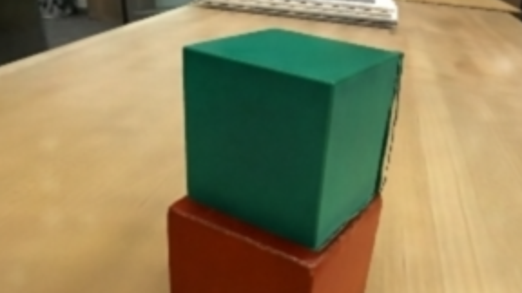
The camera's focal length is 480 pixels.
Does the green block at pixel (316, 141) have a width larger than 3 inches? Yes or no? no
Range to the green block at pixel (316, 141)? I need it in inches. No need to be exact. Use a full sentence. From the look of it, the green block at pixel (316, 141) is 4 inches from the camera.
